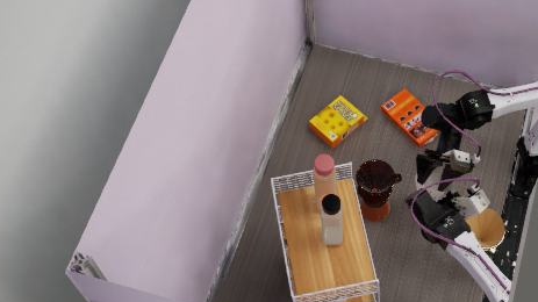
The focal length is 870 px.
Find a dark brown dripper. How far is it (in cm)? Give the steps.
Location: (385, 180)
Endpoints: (363, 199), (386, 163)
Apparent size = sqrt((386 - 363)^2 + (199 - 163)^2) = 43 px
Actual size ≈ 12.1 cm
Depth = focal length * actual size / apparent size = 870 * 12.1 / 43 = 244.8 cm
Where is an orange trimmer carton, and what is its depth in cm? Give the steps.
Location: (401, 105)
Endpoints: (391, 98), (433, 138)
Apparent size = sqrt((433 - 391)^2 + (138 - 98)^2) = 58 px
Actual size ≈ 18.2 cm
Depth = focal length * actual size / apparent size = 870 * 18.2 / 58 = 273.0 cm
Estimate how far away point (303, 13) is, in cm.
272.3
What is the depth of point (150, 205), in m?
1.79
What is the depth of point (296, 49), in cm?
279.4
